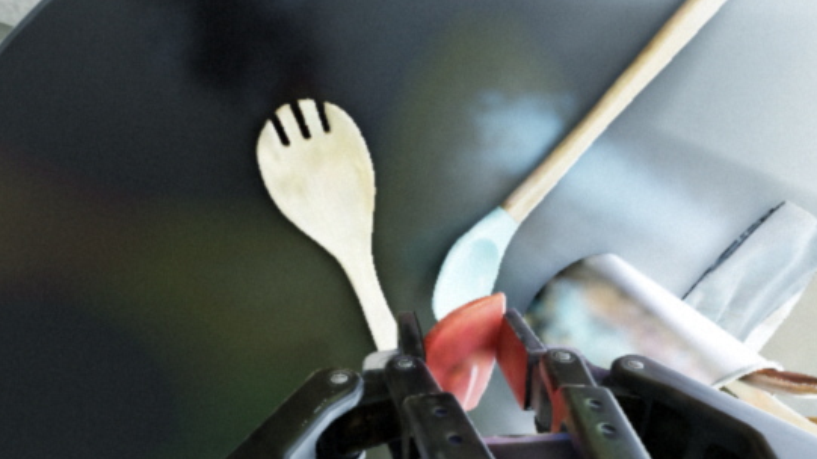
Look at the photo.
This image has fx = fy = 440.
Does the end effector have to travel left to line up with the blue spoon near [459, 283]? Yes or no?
no
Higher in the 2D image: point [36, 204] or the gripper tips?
point [36, 204]
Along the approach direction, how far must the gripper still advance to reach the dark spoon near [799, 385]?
6.6 centimetres
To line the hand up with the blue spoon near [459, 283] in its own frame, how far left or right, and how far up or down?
right: 3.7 centimetres and down: 4.2 centimetres
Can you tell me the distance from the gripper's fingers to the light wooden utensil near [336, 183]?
14.3 centimetres
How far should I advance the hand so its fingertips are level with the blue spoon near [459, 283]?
17.2 centimetres
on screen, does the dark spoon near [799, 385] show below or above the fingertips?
below
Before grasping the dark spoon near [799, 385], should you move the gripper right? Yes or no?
yes
